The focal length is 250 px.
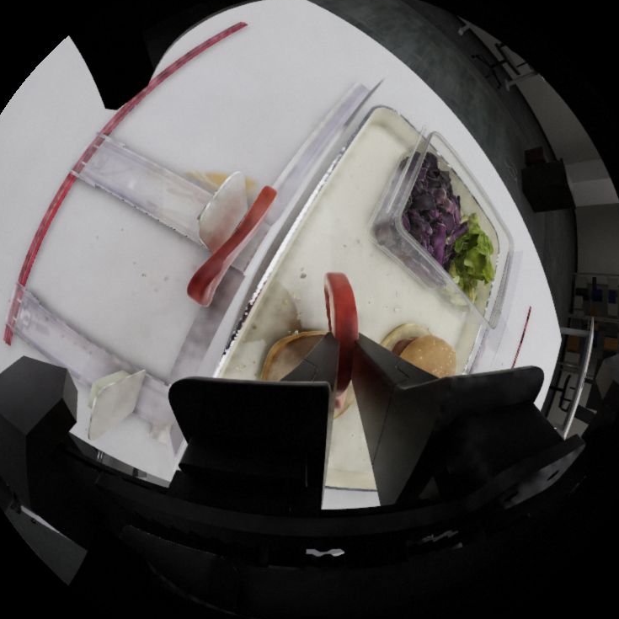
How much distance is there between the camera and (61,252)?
12.2 centimetres

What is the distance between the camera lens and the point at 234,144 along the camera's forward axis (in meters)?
0.17

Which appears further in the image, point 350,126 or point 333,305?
point 350,126

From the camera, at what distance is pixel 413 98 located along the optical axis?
235 mm

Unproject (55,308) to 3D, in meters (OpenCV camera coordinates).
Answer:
(-0.196, -0.001, 0.122)

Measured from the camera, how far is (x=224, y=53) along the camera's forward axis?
14.6 centimetres

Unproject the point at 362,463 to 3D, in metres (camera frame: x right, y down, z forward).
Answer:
(0.059, 0.171, 0.238)

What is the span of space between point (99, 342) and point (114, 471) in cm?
15.1

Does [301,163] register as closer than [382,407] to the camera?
No

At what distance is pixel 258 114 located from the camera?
0.17 m

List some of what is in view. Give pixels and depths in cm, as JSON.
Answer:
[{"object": "clear plastic container", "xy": [418, 264], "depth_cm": 20.4}, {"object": "purple cabbage", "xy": [421, 228], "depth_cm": 20.1}, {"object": "red tomato slice", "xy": [344, 296], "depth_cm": 10.4}, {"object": "clear plastic holder", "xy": [70, 346], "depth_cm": 12.6}, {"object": "lettuce leaf", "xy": [476, 255], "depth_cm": 22.8}]

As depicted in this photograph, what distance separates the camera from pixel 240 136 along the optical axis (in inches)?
6.58

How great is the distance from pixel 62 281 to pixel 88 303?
0.103 ft

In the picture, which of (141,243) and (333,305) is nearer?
(333,305)

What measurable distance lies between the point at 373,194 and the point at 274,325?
151 millimetres

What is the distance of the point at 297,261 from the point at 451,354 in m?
0.17

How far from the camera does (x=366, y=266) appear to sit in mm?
217

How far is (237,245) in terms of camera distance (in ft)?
0.41
